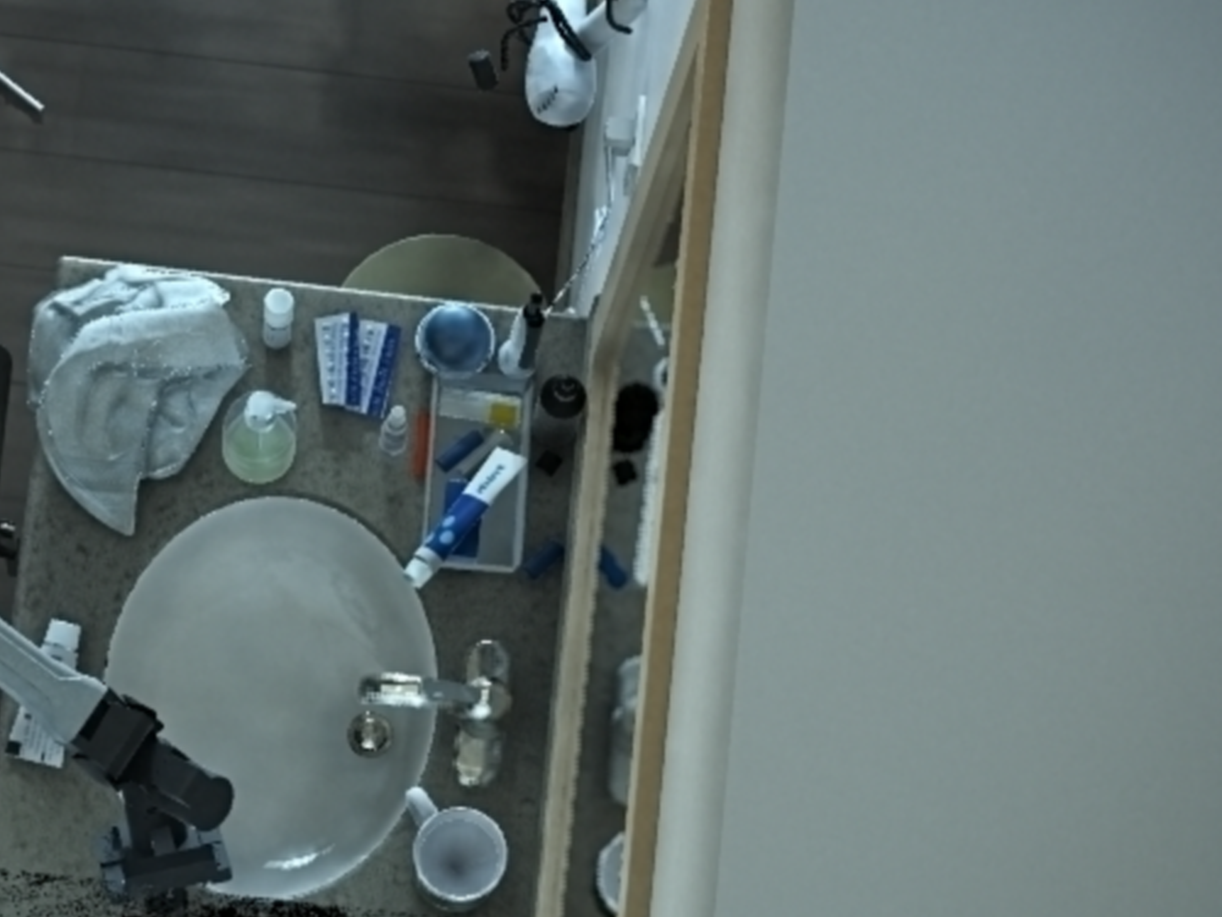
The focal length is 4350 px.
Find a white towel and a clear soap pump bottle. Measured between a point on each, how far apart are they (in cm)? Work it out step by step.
White towel: pixel (123, 348), depth ≈ 441.6 cm
Clear soap pump bottle: pixel (260, 448), depth ≈ 439.0 cm
Difference in the image plane ≈ 17.4 cm
Depth difference = 441.6 − 439.0 = 2.6 cm
Distance = √(difference in the image plane² + depth difference²) = √(17.4² + 2.6²) = 17.6 cm
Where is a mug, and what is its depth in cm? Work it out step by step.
Location: (446, 874)
Opposite edges: (413, 852), (505, 843)
Apparent size = √((505 − 413)² + (852 − 843)²) = 92 px
Physical size ≈ 9.2 cm
Depth = focal length × physical size ÷ apparent size = 4350 × 9.2 ÷ 92 = 435.0 cm
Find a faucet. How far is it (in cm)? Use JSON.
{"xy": [482, 671], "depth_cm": 445.3}
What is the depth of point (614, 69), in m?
4.915
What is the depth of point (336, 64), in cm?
550.6
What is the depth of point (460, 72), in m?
5.514
